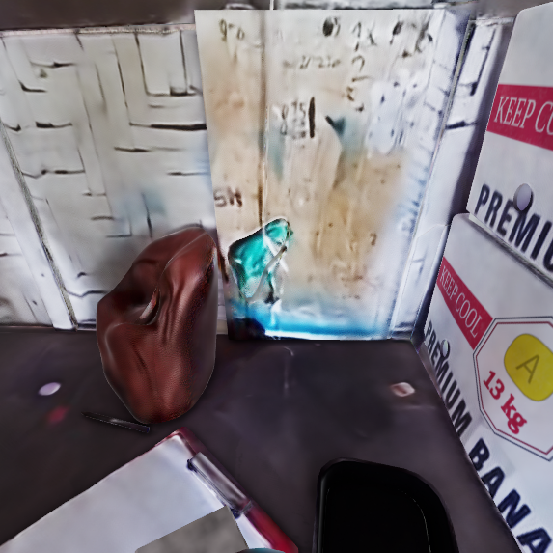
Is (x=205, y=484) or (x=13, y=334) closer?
(x=205, y=484)

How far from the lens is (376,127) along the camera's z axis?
48.8cm

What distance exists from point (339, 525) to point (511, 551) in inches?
7.14

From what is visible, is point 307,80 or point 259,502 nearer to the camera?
point 259,502

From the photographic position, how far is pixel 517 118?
0.414m

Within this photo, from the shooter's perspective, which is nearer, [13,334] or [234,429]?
[234,429]

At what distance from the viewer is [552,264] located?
13.90 inches

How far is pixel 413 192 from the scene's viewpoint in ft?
1.754

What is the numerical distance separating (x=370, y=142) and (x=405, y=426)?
0.404m

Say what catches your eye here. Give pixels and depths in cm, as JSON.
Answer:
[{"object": "reddish-brown pouch", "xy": [157, 377], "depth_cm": 45.2}]

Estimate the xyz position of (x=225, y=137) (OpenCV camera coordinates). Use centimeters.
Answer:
(-7.4, -18.8, 48.3)

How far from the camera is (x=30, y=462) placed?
16.09 inches

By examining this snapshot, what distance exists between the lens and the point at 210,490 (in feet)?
1.230

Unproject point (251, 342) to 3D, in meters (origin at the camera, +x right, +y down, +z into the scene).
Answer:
(-0.053, 0.133, 0.662)

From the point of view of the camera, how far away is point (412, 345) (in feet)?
2.195

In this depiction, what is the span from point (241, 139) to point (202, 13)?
0.460 ft

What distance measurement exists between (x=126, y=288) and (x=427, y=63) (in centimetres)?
50.4

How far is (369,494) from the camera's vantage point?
1.245 ft
